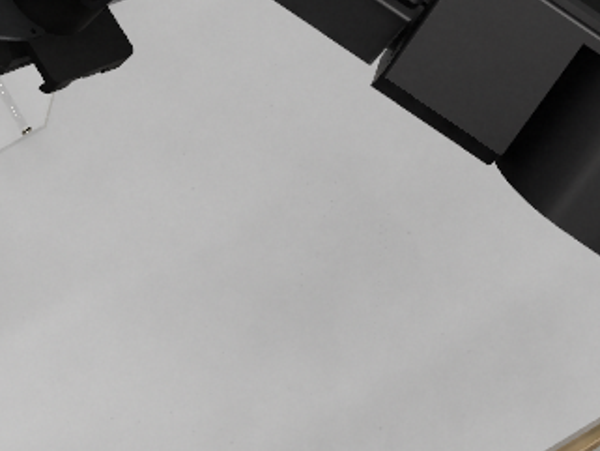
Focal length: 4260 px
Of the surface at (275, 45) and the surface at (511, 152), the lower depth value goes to the surface at (511, 152).
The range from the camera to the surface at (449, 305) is 259 centimeters.
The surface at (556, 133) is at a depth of 224 centimeters.
